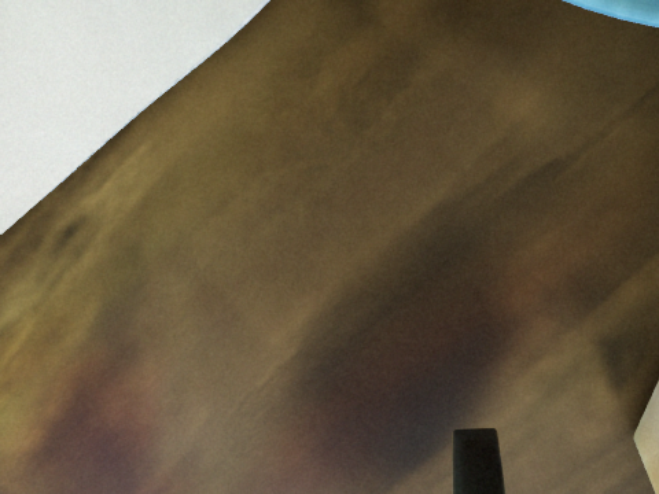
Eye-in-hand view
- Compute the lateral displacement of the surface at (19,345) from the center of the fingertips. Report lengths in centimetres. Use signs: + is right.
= -13.1
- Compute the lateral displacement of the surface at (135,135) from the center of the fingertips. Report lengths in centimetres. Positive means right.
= -9.6
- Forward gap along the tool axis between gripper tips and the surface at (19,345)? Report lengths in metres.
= 0.088
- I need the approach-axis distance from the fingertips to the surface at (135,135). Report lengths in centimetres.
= 7.8
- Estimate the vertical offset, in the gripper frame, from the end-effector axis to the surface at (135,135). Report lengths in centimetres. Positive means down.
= -4.6
